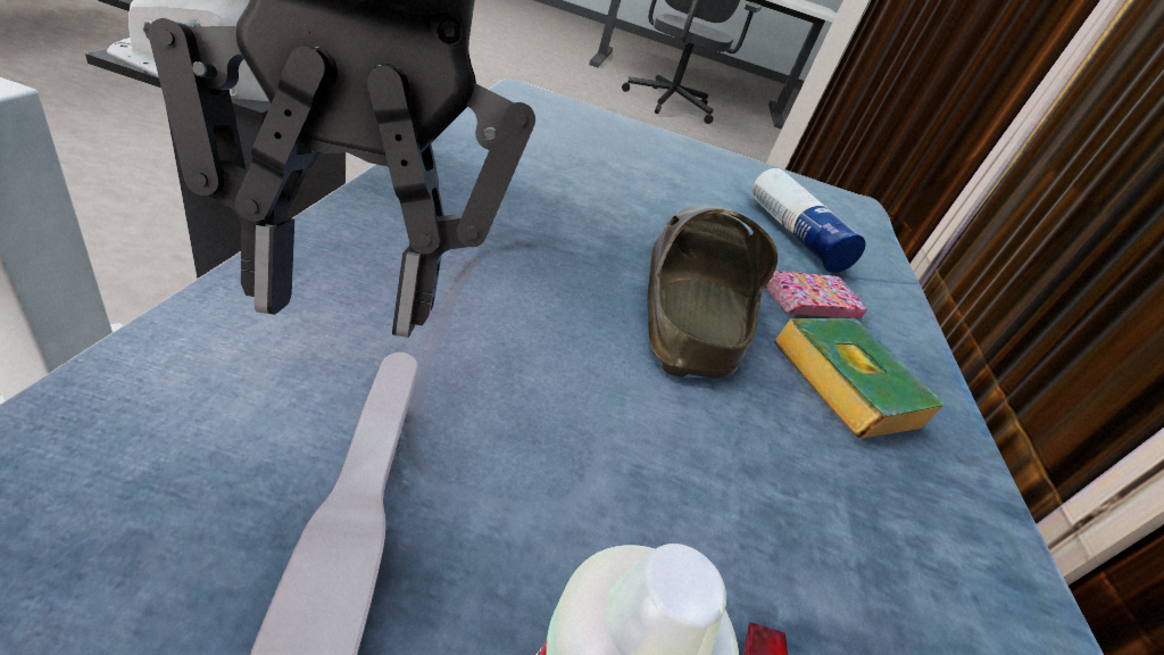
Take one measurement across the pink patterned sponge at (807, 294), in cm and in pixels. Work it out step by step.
Real span ≈ 10.5 cm
Opposite edges: (768, 291), (860, 299)
Span in the image = √((860 - 768)² + (299 - 291)²) = 92 px
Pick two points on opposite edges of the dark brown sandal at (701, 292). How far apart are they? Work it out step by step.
Real span ≈ 11.0 cm
Opposite edges: (649, 276), (758, 310)
Span in the image = √((758 - 649)² + (310 - 276)²) = 114 px
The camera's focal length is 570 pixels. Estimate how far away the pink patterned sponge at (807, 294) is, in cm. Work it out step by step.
Distance = focal length × real span / span in the image = 570 × 10.5 / 92 = 65.1 cm
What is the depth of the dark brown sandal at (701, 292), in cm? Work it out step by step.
Distance = focal length × real span / span in the image = 570 × 11.0 / 114 = 55.0 cm
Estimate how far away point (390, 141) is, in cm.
21.1
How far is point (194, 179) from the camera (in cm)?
21.2
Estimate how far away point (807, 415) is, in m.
0.47
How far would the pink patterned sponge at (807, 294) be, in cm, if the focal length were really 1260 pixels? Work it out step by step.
Distance = focal length × real span / span in the image = 1260 × 10.5 / 92 = 143.8 cm
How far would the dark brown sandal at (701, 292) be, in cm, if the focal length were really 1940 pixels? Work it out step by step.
Distance = focal length × real span / span in the image = 1940 × 11.0 / 114 = 187.2 cm
